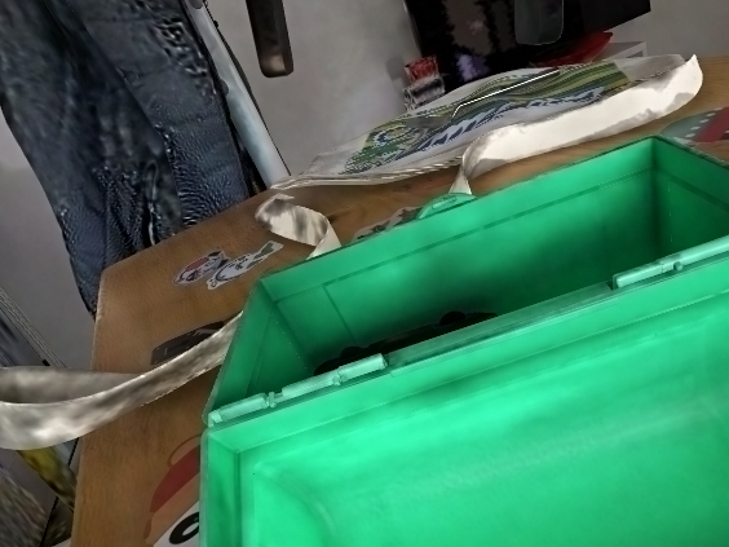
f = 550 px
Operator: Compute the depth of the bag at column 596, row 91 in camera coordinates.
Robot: Approx. 455 millimetres
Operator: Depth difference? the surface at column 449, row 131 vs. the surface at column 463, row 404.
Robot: Approx. 377 millimetres
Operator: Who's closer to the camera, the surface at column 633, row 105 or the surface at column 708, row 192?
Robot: The surface at column 708, row 192
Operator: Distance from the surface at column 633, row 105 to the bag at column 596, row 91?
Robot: Approx. 114 millimetres
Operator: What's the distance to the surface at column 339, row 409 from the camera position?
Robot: Approx. 121 millimetres
